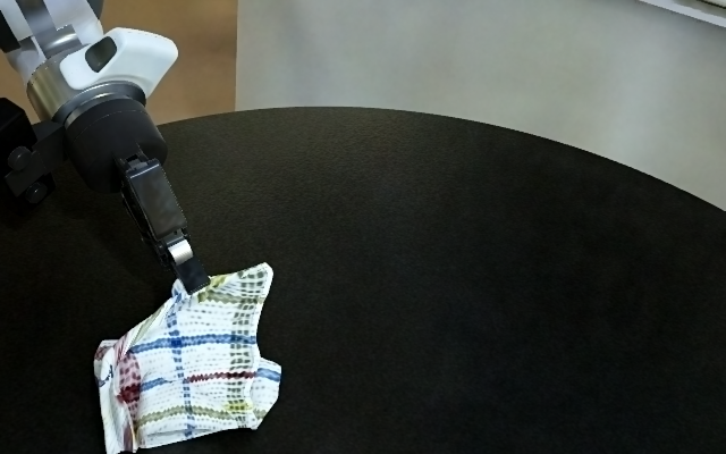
Input: What's the depth of the spot at pixel column 92, row 90 in this frame?
Output: 70.1 centimeters.
Input: Determine whether the white checkered cloth located at column 179, row 363 is positioned at a distance of less than 30 centimeters from the camera.
Output: No.
Input: Give the depth of the spot at pixel column 687, row 199 relative to the camera.
Output: 96.6 centimeters.
Input: The spot at pixel column 491, row 270 is how far from the camera?
Output: 83.6 centimeters.
Input: Work out how far the spot at pixel column 303, row 103 is from the white checkered cloth located at column 179, row 363.
Output: 94.2 centimeters.
Input: Estimate depth: the spot at pixel column 143, row 132.
Output: 70.3 centimeters.
Input: Report the depth value at the spot at pixel column 622, row 286.
Output: 84.2 centimeters.
